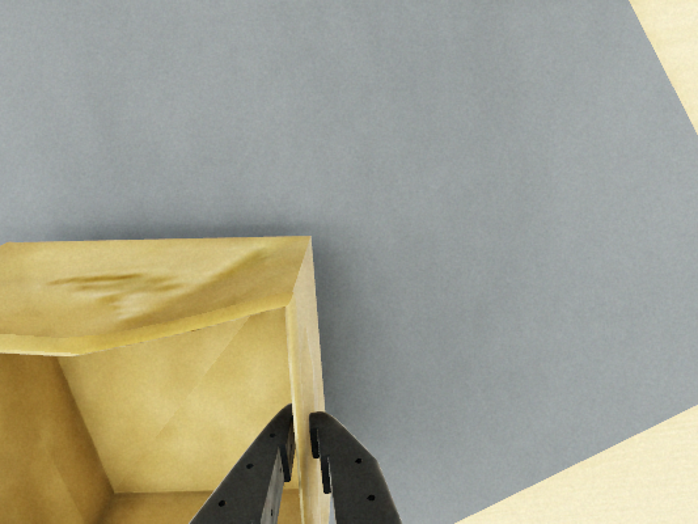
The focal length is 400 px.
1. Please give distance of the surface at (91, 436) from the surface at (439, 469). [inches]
~6.6 inches.
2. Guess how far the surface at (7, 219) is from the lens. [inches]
~6.0 inches.
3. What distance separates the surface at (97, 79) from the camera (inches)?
~5.1 inches.
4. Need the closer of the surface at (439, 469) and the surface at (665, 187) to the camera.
The surface at (665, 187).
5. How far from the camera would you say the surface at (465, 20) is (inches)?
~4.7 inches.
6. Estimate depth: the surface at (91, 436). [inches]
~6.9 inches.
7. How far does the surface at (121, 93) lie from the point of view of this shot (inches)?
~5.2 inches.
